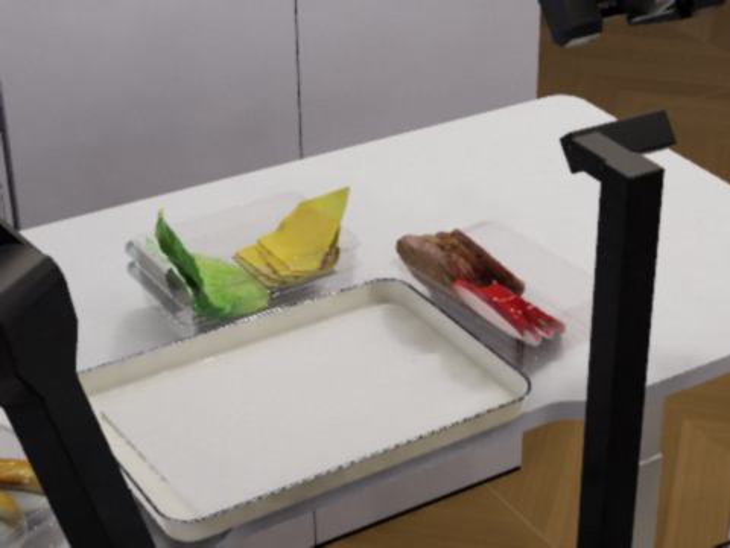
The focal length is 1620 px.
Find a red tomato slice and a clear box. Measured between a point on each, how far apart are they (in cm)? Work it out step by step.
Red tomato slice: at (499, 311), depth ≈ 151.2 cm
Clear box: at (333, 276), depth ≈ 160.9 cm
Difference across the image ≈ 16.7 cm
Depth difference = 160.9 − 151.2 = 9.7 cm
Straight-line distance = √(difference across the image² + depth difference²) = √(16.7² + 9.7²) = 19.3 cm
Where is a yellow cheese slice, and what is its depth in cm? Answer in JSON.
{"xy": [304, 229], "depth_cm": 166.9}
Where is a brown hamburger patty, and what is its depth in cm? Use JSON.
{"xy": [426, 262], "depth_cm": 158.5}
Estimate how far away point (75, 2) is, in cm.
196.1
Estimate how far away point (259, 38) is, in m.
2.128
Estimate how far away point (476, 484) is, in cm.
274.5
